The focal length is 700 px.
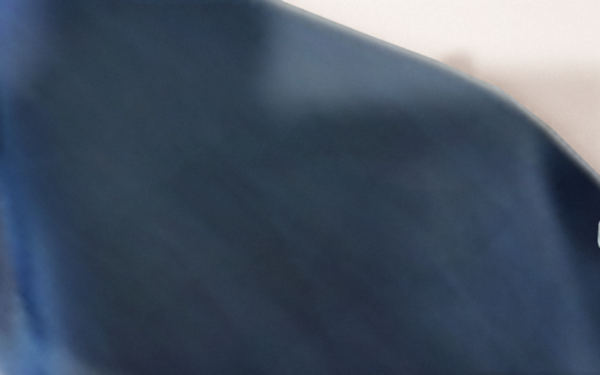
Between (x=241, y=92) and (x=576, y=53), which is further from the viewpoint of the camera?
(x=576, y=53)

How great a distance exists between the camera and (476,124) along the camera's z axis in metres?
0.09

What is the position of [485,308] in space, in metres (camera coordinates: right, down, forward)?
(0.021, 0.014, 0.081)

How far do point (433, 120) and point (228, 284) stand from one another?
33 mm

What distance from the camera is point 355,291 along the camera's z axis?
0.261 ft

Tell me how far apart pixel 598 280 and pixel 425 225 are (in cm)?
2.4

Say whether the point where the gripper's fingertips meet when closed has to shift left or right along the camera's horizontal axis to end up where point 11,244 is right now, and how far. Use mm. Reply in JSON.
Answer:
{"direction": "left", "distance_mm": 34}

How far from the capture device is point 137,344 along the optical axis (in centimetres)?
8.2

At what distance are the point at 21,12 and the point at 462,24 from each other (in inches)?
2.98

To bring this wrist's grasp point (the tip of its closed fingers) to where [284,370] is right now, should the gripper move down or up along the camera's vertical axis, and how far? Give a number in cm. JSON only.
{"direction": "down", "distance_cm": 2.1}

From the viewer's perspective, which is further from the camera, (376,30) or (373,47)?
(376,30)

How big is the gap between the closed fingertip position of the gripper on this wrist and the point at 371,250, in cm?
1.4

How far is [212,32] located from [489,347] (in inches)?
1.97

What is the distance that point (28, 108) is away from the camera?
0.283 feet

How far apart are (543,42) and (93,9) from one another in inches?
3.16

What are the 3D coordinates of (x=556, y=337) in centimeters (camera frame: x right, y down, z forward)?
(3.0, 1.7, 8.2)

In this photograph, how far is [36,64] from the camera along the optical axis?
87mm

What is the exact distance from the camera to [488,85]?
0.10m

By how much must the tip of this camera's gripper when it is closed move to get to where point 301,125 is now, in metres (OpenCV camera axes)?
(0.002, -0.007, 0.012)

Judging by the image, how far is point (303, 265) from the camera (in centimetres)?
8.0

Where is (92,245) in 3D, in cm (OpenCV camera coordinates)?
(-2.5, 0.7, 8.4)

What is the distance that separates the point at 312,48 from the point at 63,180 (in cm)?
3.5

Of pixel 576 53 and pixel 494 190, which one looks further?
pixel 576 53

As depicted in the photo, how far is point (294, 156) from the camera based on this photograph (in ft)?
0.28

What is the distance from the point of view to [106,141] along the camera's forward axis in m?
0.08
